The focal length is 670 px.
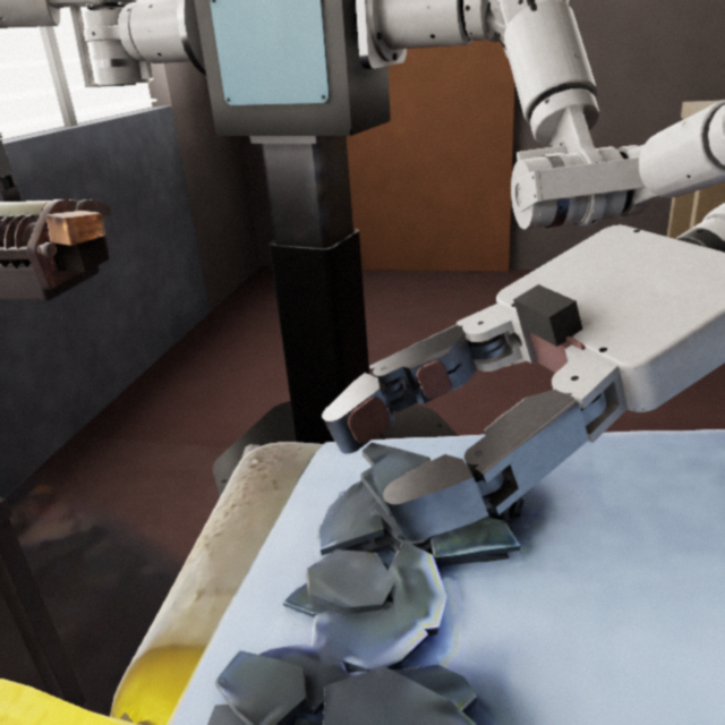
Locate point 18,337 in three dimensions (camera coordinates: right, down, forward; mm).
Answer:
(-1007, -75, 1952)

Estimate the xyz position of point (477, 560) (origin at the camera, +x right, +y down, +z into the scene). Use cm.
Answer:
(7.3, 12.5, 42.0)

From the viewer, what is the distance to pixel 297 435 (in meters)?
1.508

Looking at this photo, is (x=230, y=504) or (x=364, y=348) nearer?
(x=230, y=504)

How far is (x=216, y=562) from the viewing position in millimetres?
478

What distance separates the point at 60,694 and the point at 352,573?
3.664 feet

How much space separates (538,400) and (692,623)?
146 mm

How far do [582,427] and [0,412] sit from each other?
6.221 ft

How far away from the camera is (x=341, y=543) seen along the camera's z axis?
439 millimetres

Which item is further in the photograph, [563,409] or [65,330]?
[65,330]

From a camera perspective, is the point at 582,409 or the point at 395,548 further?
the point at 395,548

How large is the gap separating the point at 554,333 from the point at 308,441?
43.65 inches

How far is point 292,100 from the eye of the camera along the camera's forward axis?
3.731 ft

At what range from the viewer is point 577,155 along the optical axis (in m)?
0.805

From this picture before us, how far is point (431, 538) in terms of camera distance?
1.413 ft

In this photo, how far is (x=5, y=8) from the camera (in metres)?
1.253

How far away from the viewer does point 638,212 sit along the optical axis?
0.825 meters
